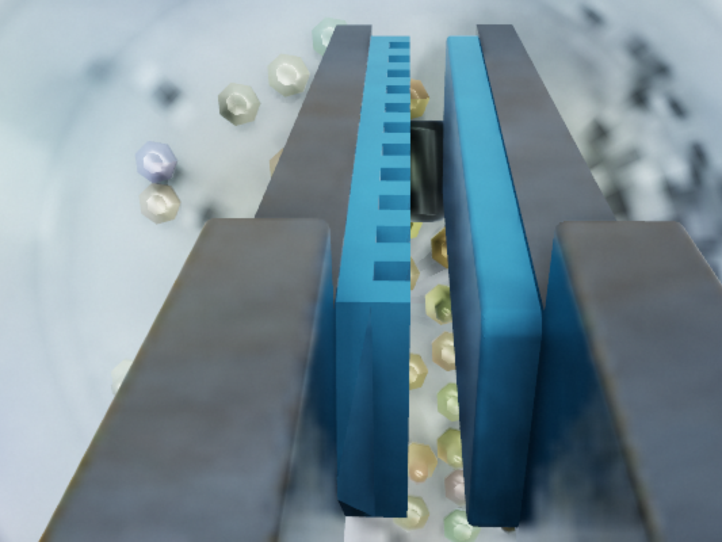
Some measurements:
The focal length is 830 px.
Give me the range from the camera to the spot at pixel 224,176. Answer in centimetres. 10.9 cm
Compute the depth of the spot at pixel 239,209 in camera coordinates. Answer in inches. 4.3 in
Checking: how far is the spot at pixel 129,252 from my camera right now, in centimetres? 11.2 cm
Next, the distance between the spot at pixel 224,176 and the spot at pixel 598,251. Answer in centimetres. 8.0 cm
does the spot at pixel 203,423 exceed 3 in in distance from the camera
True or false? False
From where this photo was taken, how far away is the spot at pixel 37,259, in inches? 4.4 in
